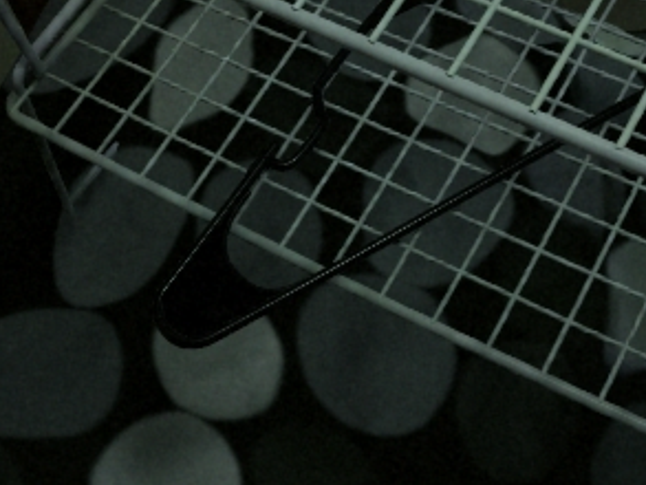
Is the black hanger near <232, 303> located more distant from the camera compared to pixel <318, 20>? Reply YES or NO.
YES

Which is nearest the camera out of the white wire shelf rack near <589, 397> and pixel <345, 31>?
pixel <345, 31>

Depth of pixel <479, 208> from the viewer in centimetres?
68.5 cm

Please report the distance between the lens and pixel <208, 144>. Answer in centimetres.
72.1 cm

